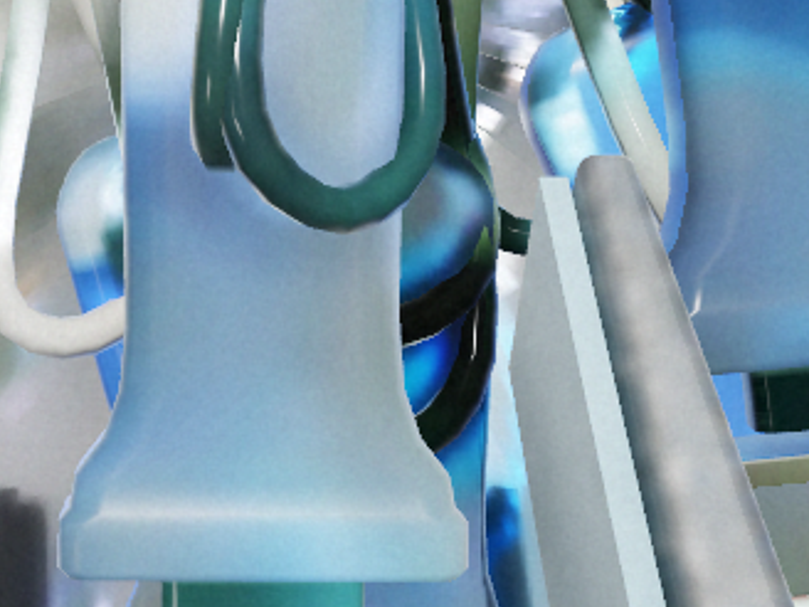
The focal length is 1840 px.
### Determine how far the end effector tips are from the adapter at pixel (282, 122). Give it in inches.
~0.7 inches

